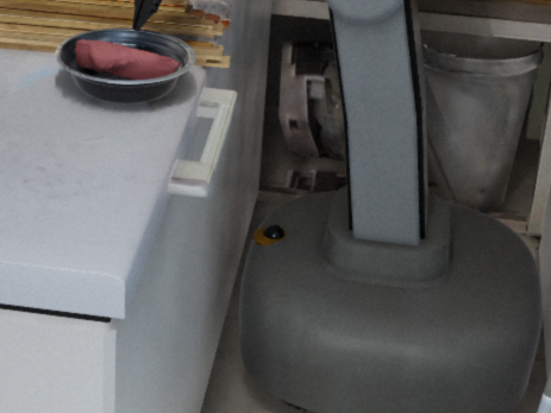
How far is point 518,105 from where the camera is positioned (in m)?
3.383

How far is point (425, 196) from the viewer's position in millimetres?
2707

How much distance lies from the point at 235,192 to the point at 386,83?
18.03 inches

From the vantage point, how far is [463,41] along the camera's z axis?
3565 mm

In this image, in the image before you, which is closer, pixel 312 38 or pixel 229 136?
pixel 229 136

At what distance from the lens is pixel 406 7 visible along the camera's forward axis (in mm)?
2498

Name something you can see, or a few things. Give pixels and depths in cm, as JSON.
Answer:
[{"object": "white handle", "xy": [187, 176], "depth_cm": 186.2}, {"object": "pink cloth", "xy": [111, 62], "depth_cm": 199.3}]

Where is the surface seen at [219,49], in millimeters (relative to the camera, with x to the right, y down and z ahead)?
(-81, -227, 2119)

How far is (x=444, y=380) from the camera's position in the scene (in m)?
2.612

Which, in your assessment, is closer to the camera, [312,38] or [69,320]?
[69,320]

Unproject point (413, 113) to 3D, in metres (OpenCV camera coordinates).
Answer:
(0.239, -0.161, 2.565)

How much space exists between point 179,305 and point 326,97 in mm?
1409

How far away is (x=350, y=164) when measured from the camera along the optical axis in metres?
2.630

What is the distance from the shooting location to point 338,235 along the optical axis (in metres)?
2.708

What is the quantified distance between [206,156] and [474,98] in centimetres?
152.2

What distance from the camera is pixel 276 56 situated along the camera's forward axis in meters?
3.890

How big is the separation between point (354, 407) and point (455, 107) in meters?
0.939

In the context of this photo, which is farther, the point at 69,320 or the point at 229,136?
the point at 229,136
